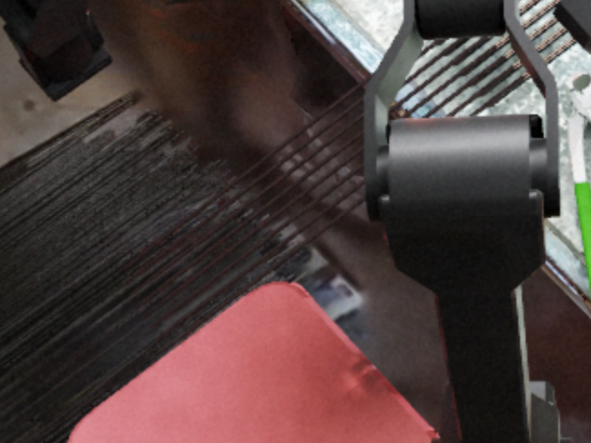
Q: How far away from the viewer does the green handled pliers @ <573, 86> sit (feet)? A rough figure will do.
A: roughly 3 ft
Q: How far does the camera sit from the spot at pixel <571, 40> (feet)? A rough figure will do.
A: roughly 3 ft
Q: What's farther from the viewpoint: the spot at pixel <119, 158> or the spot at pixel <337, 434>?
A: the spot at pixel <119, 158>
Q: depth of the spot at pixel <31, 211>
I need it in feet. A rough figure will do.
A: roughly 7 ft
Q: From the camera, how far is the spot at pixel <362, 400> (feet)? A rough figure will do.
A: roughly 4 ft
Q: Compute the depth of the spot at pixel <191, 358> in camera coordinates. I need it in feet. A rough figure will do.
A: roughly 4 ft
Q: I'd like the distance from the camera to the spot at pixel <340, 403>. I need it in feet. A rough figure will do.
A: roughly 4 ft
